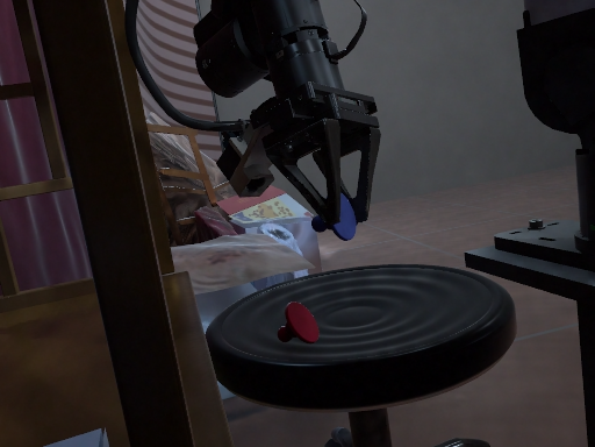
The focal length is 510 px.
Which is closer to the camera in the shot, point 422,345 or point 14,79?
point 422,345

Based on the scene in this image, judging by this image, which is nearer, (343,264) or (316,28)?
(316,28)

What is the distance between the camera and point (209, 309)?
3.801ft

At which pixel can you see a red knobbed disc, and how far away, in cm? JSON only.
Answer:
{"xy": [300, 325], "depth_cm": 45.3}

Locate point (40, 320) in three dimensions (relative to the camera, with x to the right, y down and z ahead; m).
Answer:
(-0.220, 0.083, 0.439)

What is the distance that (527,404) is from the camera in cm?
87.5

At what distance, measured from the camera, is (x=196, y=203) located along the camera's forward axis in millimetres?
1979

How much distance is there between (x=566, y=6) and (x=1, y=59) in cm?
100.7

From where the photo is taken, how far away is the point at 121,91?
0.460 ft

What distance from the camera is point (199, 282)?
108.9 centimetres

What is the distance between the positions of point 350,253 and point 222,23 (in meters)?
1.83

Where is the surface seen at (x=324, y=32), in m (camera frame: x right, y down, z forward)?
(0.023, -0.159, 0.428)

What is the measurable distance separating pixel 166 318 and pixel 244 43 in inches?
13.94

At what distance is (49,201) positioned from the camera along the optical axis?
3.549 ft

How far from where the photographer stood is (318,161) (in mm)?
458

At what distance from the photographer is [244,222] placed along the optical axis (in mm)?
1533

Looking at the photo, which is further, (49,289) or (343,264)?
(343,264)

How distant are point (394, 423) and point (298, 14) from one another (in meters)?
0.71
